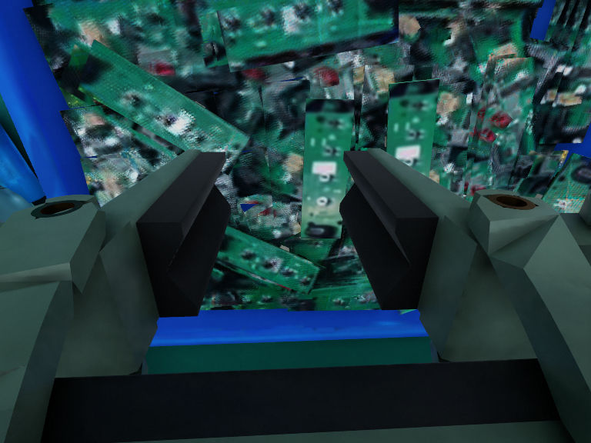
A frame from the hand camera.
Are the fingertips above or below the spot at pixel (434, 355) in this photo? above
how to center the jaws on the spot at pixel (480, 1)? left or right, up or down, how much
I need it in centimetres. right by 9.9 centimetres, up by 6.3 centimetres
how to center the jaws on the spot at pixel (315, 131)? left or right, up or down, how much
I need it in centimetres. right by 1.8 centimetres, up by 0.3 centimetres
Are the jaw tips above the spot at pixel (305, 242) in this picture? yes
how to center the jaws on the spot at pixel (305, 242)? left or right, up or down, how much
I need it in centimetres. right by 1.5 centimetres, down by 7.2 centimetres
